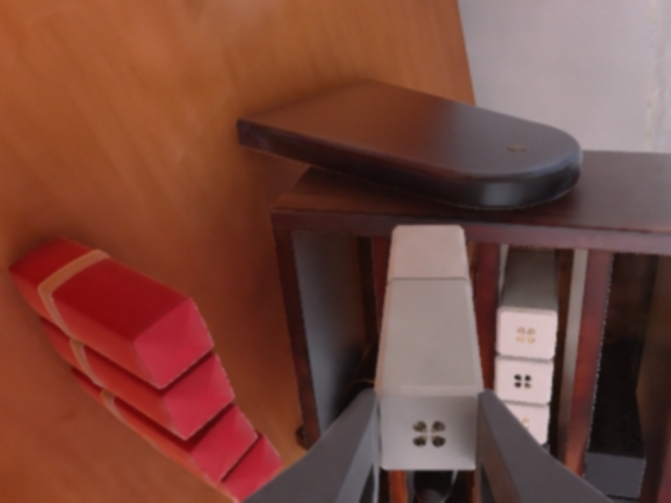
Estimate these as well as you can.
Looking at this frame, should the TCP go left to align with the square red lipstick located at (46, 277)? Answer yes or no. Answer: Yes
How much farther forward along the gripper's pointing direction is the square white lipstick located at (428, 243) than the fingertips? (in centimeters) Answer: Still 6.0 cm.
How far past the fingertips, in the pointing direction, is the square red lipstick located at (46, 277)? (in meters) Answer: 0.077 m more.
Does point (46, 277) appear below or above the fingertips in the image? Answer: Point (46, 277) appears above the fingertips in the image.
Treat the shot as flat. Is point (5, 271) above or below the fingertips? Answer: Point (5, 271) appears above the fingertips in the shot.
